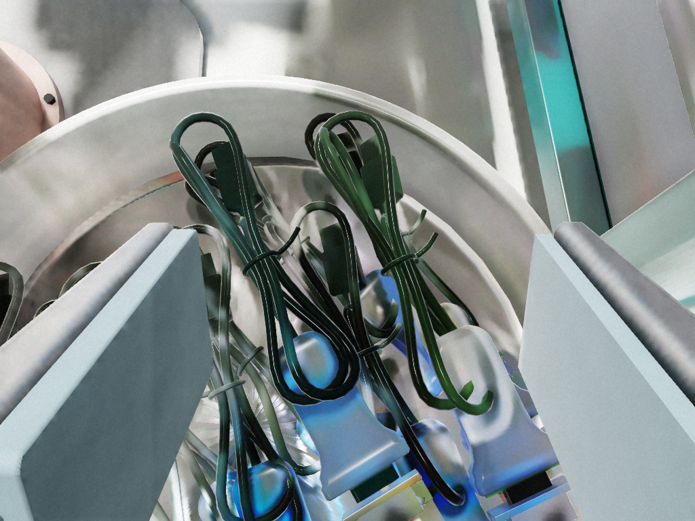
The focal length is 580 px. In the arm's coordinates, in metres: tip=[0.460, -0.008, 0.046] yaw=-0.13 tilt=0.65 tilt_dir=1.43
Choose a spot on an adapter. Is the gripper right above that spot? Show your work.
Adapter: pixel (473, 366)
Where the gripper would land: (360, 367)
Error right in the picture ~ 0.040 m
Error up in the picture ~ 0.000 m
Picture right, in the arm's axes = (cos(yaw), sin(yaw)) = (cos(-0.13), sin(-0.13)) = (0.992, -0.130)
Picture up, in the arm's axes = (-sin(yaw), cos(yaw)) = (0.130, 0.992)
Move = error right * picture right + error up * picture up = 0.040 * (0.992, -0.130) + 0.000 * (0.130, 0.992) = (0.040, -0.005) m
Goal = tip + move = (0.460, -0.008) + (0.040, -0.005) = (0.500, -0.013) m
Length of the move = sqrt(0.040**2 + (-0.005)**2) = 0.040 m
Lined up (within 0.02 m)? 0.040 >= 0.02, so no
